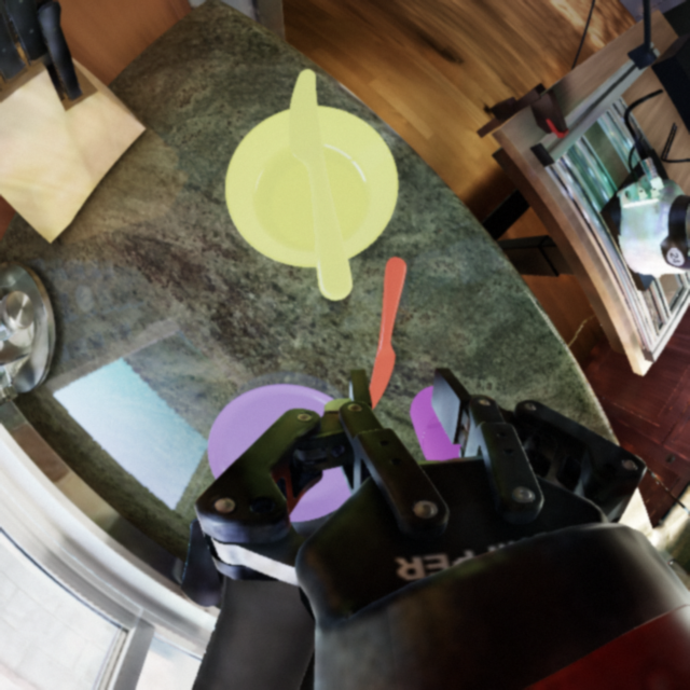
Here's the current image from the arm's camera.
The yellow knife at x=304, y=139 is located 17.3 cm from the end effector's fingertips.
Point x=280, y=621 is located 33.3 cm from the end effector's fingertips.
The red-orange knife at x=395, y=288 is located 20.7 cm from the end effector's fingertips.
The black knife handle at x=70, y=81 is located 34.9 cm from the end effector's fingertips.
